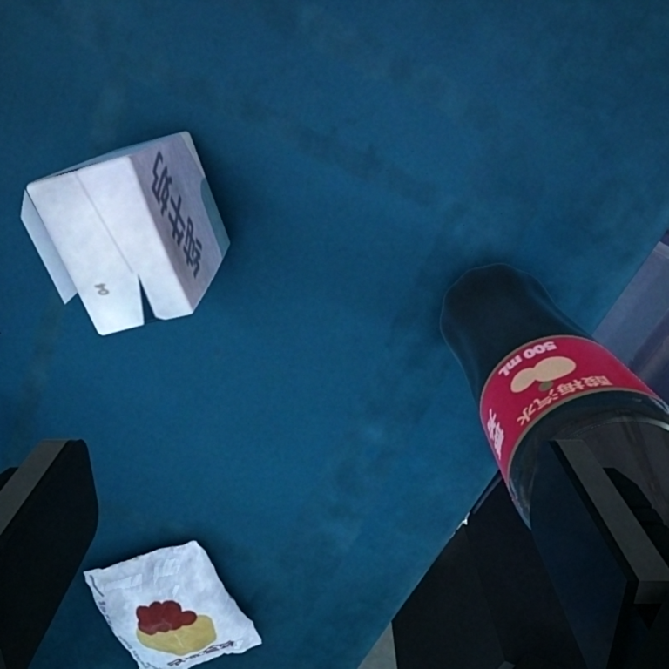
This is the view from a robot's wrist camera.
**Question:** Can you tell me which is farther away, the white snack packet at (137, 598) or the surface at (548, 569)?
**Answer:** The white snack packet at (137, 598) sits farther back.

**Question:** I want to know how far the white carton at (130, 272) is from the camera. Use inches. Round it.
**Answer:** 9 in or so.

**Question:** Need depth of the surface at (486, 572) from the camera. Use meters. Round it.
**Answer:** Its depth is about 0.57 m.

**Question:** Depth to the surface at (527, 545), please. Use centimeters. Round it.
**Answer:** Roughly 65 cm from the viewpoint.

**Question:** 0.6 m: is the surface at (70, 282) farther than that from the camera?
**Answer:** no

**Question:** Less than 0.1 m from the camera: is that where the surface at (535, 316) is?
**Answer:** no

